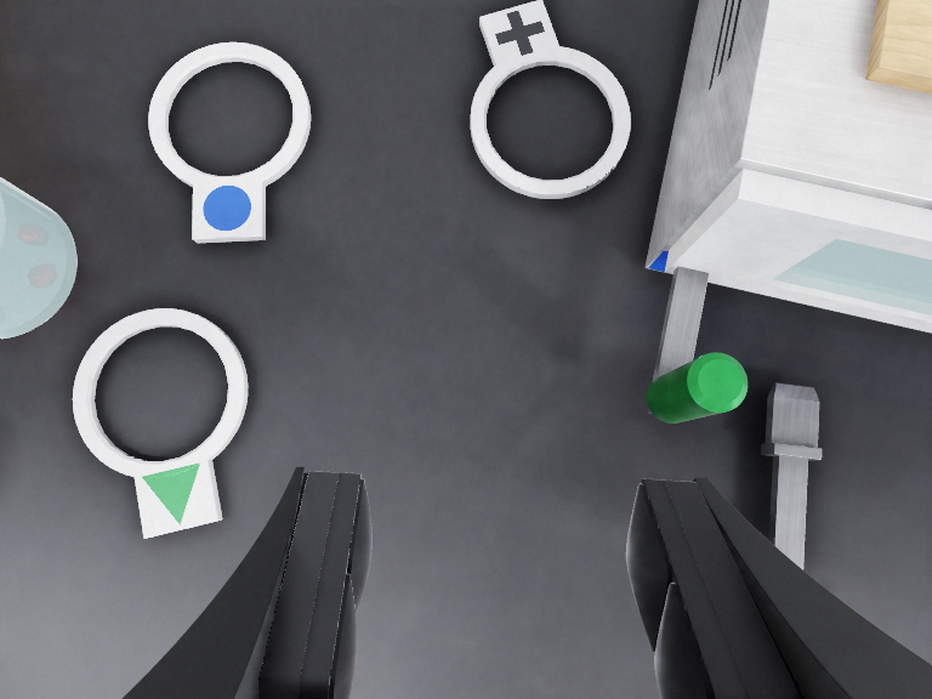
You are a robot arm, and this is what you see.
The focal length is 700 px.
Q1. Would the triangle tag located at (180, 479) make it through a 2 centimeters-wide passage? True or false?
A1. False

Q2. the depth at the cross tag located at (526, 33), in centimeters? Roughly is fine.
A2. 27 centimeters

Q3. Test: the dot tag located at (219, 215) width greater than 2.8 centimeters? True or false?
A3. True

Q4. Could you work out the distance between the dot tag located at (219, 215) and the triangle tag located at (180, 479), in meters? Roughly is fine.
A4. 0.10 meters

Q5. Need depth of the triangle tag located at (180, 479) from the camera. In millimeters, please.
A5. 244 millimeters

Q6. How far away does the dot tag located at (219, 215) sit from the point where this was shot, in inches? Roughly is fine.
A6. 10 inches

